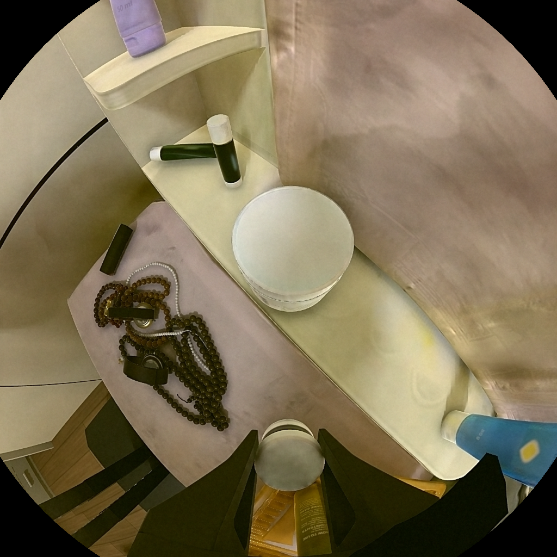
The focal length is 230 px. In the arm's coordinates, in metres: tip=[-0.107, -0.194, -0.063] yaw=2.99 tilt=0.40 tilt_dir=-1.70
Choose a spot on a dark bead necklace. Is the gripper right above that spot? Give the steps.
Dark bead necklace: pixel (209, 391)
Where the gripper would land: (287, 428)
Error right in the image ~ -0.082 m
Error up in the image ~ -0.005 m, after correcting for the viewing angle (in raw pixels, the point is above the landing spot)
Image right, in the arm's axes = (cos(yaw), sin(yaw)) = (cos(2.99), sin(2.99)) = (-0.989, 0.151)
Image up, in the arm's axes = (-sin(yaw), cos(yaw)) = (-0.151, -0.989)
Move = error right * image right + error up * image up = -0.082 * (-0.989, 0.151) + (-0.005) * (-0.151, -0.989) = (0.082, -0.007) m
New position = tip + move = (-0.107, -0.194) + (0.082, -0.007) = (-0.025, -0.201) m
Distance to move = sqrt(0.082**2 + (-0.007)**2) = 0.082 m
Lined up (within 0.02 m)? 0.082 >= 0.02, so no
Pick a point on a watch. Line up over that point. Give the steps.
Watch: pixel (146, 314)
Where the gripper would land: (287, 428)
Error right in the image ~ -0.158 m
Error up in the image ~ 0.076 m
Image right, in the arm's axes = (cos(yaw), sin(yaw)) = (cos(2.99), sin(2.99)) = (-0.989, 0.151)
Image up, in the arm's axes = (-sin(yaw), cos(yaw)) = (-0.151, -0.989)
Move = error right * image right + error up * image up = -0.158 * (-0.989, 0.151) + 0.076 * (-0.151, -0.989) = (0.145, -0.099) m
New position = tip + move = (-0.107, -0.194) + (0.145, -0.099) = (0.038, -0.293) m
Distance to move = sqrt(0.145**2 + (-0.099)**2) = 0.176 m
Lined up before the move (within 0.02 m)? 0.176 >= 0.02, so no
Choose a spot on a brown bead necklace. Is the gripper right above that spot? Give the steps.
Brown bead necklace: pixel (143, 297)
Where the gripper would land: (287, 428)
Error right in the image ~ -0.176 m
Error up in the image ~ 0.099 m
Image right, in the arm's axes = (cos(yaw), sin(yaw)) = (cos(2.99), sin(2.99)) = (-0.989, 0.151)
Image up, in the arm's axes = (-sin(yaw), cos(yaw)) = (-0.151, -0.989)
Move = error right * image right + error up * image up = -0.176 * (-0.989, 0.151) + 0.099 * (-0.151, -0.989) = (0.159, -0.124) m
New position = tip + move = (-0.107, -0.194) + (0.159, -0.124) = (0.052, -0.318) m
Distance to move = sqrt(0.159**2 + (-0.124)**2) = 0.202 m
Lined up (within 0.02 m)? 0.202 >= 0.02, so no
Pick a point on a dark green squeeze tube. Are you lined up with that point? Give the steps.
Dark green squeeze tube: pixel (174, 153)
Where the gripper would land: (287, 428)
Error right in the image ~ -0.110 m
Error up in the image ~ 0.225 m
Image right, in the arm's axes = (cos(yaw), sin(yaw)) = (cos(2.99), sin(2.99)) = (-0.989, 0.151)
Image up, in the arm's axes = (-sin(yaw), cos(yaw)) = (-0.151, -0.989)
Move = error right * image right + error up * image up = -0.110 * (-0.989, 0.151) + 0.225 * (-0.151, -0.989) = (0.075, -0.239) m
New position = tip + move = (-0.107, -0.194) + (0.075, -0.239) = (-0.032, -0.433) m
Distance to move = sqrt(0.075**2 + (-0.239)**2) = 0.250 m
Lined up (within 0.02 m)? 0.250 >= 0.02, so no
